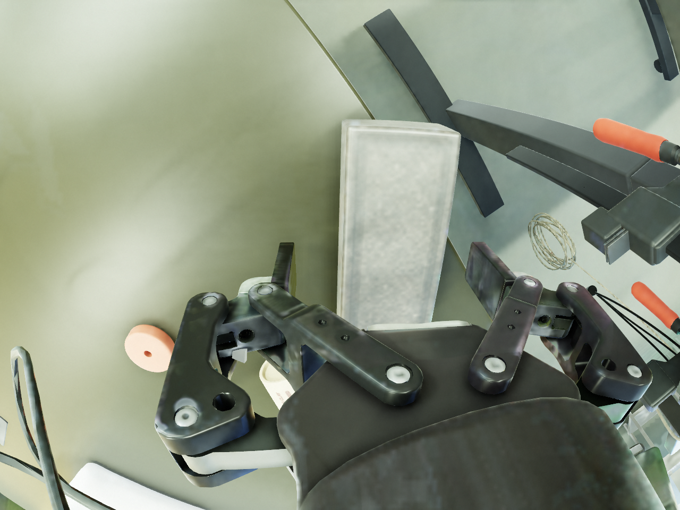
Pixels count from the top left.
The picture puts the spot at (386, 353) at a depth of 8.5 cm.
Between the spot at (250, 172) and the orange disc at pixel (156, 355), the one that lies farther from the camera is the orange disc at pixel (156, 355).
From the viewpoint of this photo, the grey block at pixel (402, 210) is 15.4 cm away.
Comparing the spot at (247, 33) with the spot at (200, 313), the nearer to the camera is the spot at (200, 313).
